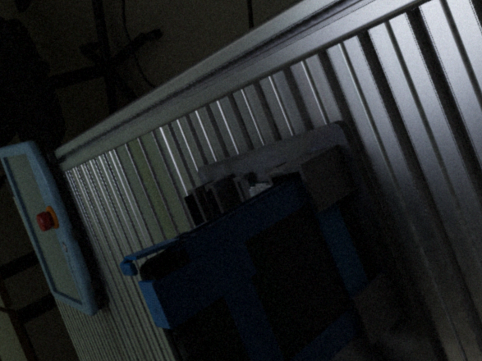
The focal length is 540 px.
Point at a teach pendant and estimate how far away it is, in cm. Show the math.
Location: (52, 201)
Edges: (22, 141), (87, 315)
Size in the image = sqrt((87 - 22)^2 + (315 - 141)^2) = 186 px
Physical size: about 29.8 cm
Distance = focal length * physical size / size in the image = 540 * 29.8 / 186 = 86.5 cm
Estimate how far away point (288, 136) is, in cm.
42.1
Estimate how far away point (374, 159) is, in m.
0.36
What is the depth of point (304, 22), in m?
0.39
